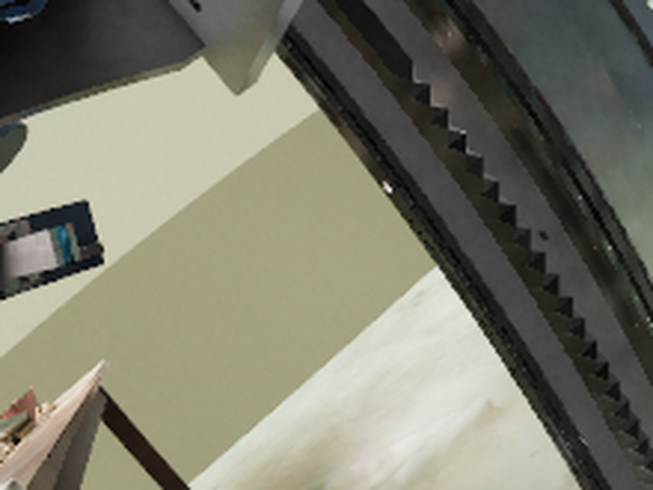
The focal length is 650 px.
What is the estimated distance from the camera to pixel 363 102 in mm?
317

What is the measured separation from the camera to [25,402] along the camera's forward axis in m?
1.15

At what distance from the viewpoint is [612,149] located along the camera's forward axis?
0.21 meters

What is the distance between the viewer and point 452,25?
202mm

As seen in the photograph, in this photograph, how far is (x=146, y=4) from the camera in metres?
0.29

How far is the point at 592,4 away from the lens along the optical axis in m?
0.25

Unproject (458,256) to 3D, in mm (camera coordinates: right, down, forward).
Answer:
(67, 5, 327)

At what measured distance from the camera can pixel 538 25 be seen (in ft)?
0.68

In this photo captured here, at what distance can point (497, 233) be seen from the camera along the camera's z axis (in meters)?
0.28

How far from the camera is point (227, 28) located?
267 mm
